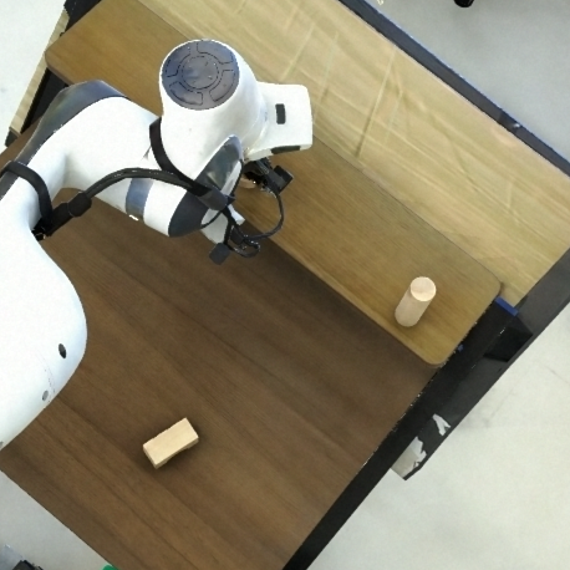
In the real scene, the wooden column at (x=415, y=310) and point (x=405, y=171) are separated by 0.20 m, point to point.
In this image, the depth of the wooden column at (x=415, y=310) is roughly 1.24 m.
The wooden arch block at (x=171, y=438) has a depth from the camera of 1.32 m.
